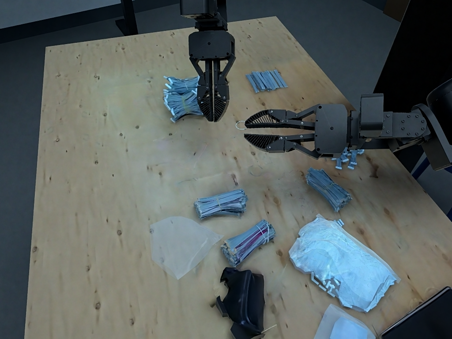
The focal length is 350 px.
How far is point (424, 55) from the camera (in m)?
0.782
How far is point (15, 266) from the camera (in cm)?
140.5
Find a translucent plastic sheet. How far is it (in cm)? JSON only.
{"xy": [172, 241], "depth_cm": 64.2}
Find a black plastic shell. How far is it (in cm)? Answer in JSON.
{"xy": [240, 310], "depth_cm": 56.2}
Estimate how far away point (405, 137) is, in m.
0.500
